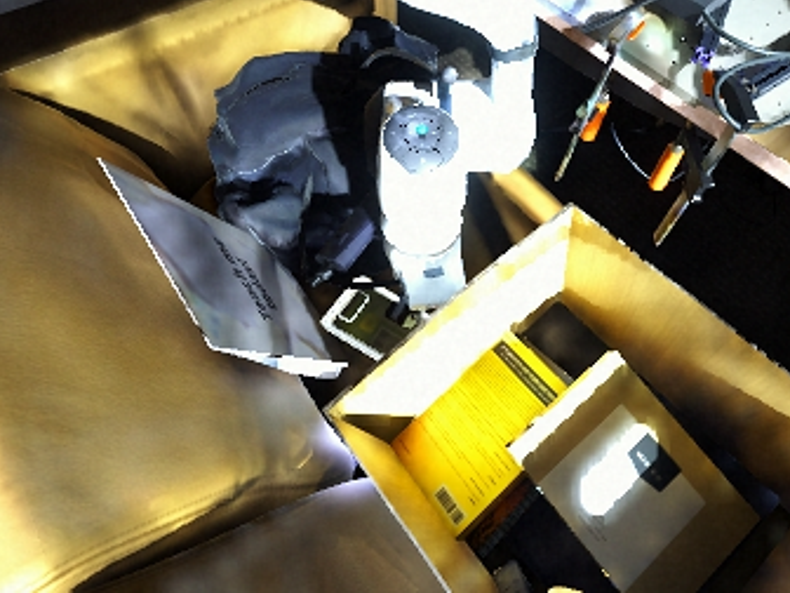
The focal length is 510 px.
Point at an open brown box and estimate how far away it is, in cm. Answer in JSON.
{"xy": [675, 347], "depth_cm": 54.0}
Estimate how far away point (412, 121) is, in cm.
44.5
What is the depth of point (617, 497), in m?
0.524
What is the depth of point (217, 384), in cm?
42.3
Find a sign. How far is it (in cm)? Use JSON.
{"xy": [276, 325], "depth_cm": 55.5}
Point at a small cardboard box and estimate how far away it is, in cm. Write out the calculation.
Position in the image: (650, 540)
Edge pixels: (576, 536), (690, 438)
Size in the image = √((690 − 576)² + (536 − 438)²) = 150 px
Actual size ≈ 16.1 cm
Depth = focal length × actual size ÷ size in the image = 510 × 16.1 ÷ 150 = 54.7 cm
